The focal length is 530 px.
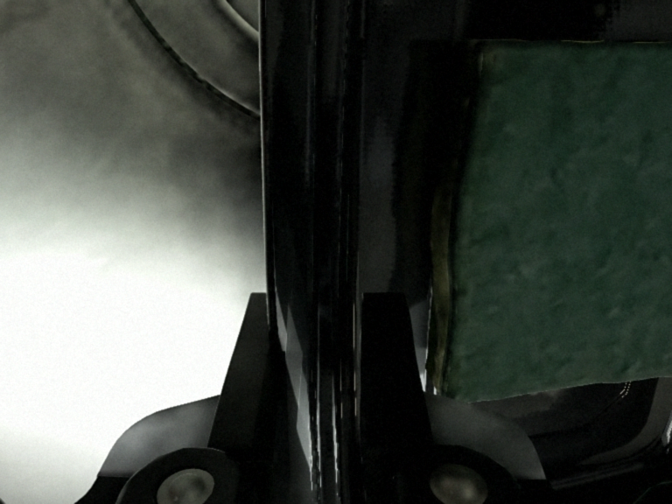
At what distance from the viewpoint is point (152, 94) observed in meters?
0.11

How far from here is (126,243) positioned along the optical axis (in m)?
0.12

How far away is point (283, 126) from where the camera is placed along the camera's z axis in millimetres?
61

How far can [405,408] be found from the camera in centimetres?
6.2

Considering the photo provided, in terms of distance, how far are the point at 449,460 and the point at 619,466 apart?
0.503ft

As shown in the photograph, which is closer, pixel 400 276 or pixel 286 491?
pixel 286 491

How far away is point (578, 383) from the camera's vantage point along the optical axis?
0.13 m

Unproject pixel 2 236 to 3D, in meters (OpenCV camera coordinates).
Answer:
(-0.073, -0.003, 0.115)

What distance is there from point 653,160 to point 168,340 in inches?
4.64

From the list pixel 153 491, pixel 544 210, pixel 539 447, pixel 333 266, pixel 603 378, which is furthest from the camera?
pixel 539 447

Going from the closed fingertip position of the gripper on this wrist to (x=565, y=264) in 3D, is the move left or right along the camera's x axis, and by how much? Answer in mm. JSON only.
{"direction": "right", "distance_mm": 50}

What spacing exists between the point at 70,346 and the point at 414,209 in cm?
8.9

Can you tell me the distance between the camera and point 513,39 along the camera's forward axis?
99 mm

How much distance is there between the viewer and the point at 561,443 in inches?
6.43

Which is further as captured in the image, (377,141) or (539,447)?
(539,447)

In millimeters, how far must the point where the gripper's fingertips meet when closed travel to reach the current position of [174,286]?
53

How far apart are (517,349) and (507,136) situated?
0.05 metres

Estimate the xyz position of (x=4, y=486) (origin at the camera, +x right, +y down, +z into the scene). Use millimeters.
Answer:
(-86, 61, 138)

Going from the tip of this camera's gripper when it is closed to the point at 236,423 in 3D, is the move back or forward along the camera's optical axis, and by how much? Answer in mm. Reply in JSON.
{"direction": "back", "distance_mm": 34}

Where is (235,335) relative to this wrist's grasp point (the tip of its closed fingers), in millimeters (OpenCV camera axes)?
(-25, 6, 44)

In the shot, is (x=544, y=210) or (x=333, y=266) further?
(x=544, y=210)

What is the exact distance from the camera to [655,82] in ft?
0.34

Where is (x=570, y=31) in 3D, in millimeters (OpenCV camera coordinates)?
(51, -47, 114)

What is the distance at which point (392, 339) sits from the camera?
0.07m

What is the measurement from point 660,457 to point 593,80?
13.4 cm

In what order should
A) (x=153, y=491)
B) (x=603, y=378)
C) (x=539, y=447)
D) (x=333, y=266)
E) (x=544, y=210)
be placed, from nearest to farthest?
1. (x=153, y=491)
2. (x=333, y=266)
3. (x=544, y=210)
4. (x=603, y=378)
5. (x=539, y=447)

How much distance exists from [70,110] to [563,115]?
3.90 inches
